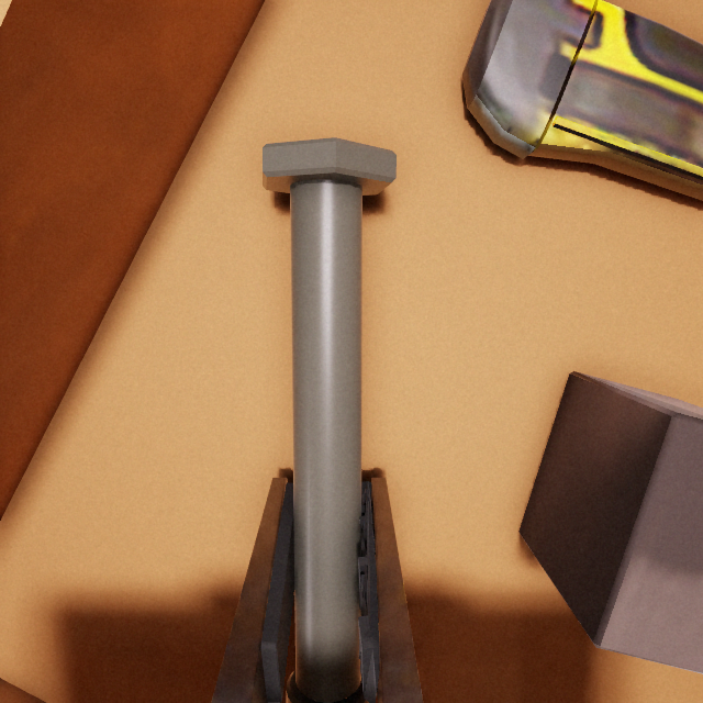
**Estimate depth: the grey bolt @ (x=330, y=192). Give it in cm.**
around 12.0 cm

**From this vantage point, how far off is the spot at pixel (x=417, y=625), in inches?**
around 6.6 in

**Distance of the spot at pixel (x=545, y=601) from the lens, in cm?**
around 16.7 cm

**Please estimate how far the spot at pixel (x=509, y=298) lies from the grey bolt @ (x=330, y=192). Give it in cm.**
around 6.4 cm

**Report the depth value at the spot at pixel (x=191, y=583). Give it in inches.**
around 6.6 in

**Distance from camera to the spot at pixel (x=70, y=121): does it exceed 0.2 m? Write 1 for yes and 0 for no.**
0

